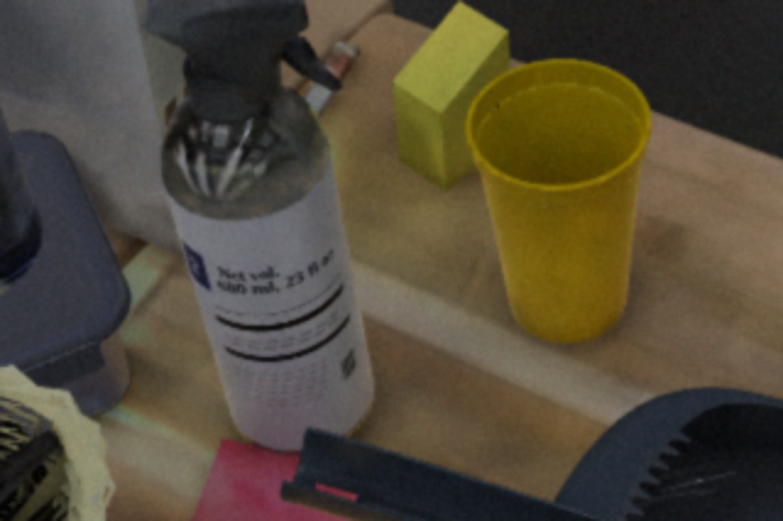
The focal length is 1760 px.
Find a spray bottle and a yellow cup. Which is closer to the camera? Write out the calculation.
Spray bottle: at (238, 216), depth ≈ 71.5 cm
Yellow cup: at (576, 258), depth ≈ 83.2 cm
Compare the depths: 71.5 < 83.2
Closer: spray bottle
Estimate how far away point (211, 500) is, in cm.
82.1
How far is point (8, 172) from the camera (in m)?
0.80
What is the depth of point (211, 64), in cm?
68.6
